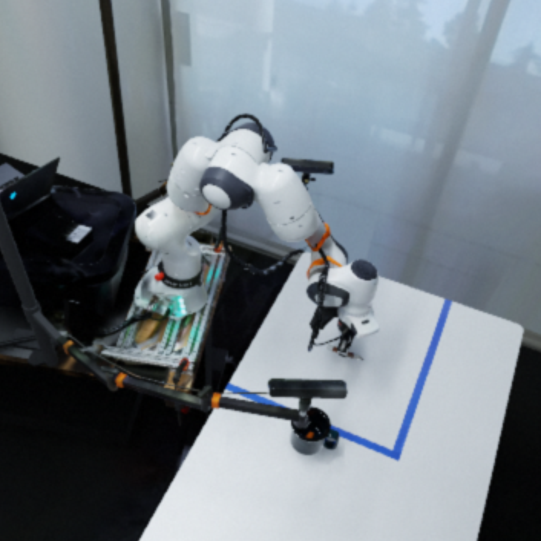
Camera-wise, the dark mug at (x=307, y=448) or point (x=167, y=301), which is closer? Format: JSON
Answer: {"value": "dark mug at (x=307, y=448)"}
How far is the black box at (x=63, y=232) from where the picture was taken (metres)? Format: JSON
Answer: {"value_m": 1.78}
Depth to point (x=483, y=454), please. I need it in metres. Format: JSON
Answer: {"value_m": 1.62}
What's the difference between how far point (x=452, y=325) is and how far point (x=195, y=160) is from the camera (metres)? Format: JSON
Answer: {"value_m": 0.53}
checking depth order, point (x=63, y=388) or point (x=22, y=331) nearer the camera? Format: JSON
Answer: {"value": "point (x=22, y=331)"}
distance from the black box at (x=63, y=232) to point (x=86, y=330) (metres)? Format: JSON
Answer: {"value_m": 0.29}
